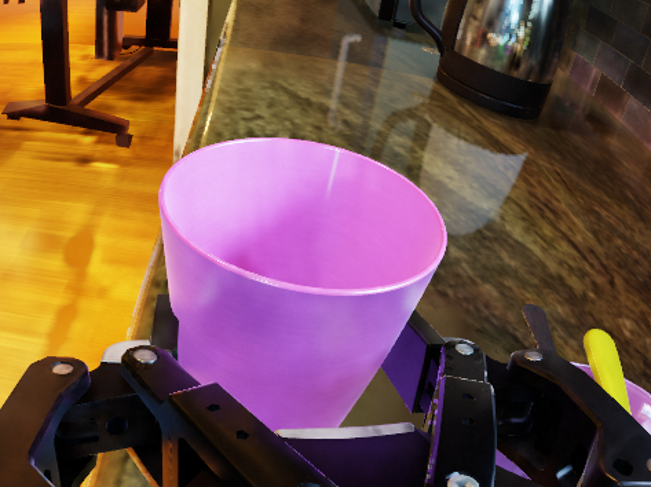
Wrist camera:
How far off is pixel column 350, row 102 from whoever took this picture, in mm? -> Estimated at 541 millimetres.
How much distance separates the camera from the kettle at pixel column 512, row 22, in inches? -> The camera is 22 inches from the kettle at pixel column 512, row 22.
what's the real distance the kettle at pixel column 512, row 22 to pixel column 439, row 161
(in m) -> It comes to 0.23 metres.
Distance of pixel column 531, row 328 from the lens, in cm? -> Around 27 centimetres.
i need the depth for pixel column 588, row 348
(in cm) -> Roughly 27 centimetres.
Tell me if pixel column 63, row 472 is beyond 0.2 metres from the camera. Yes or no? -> No.
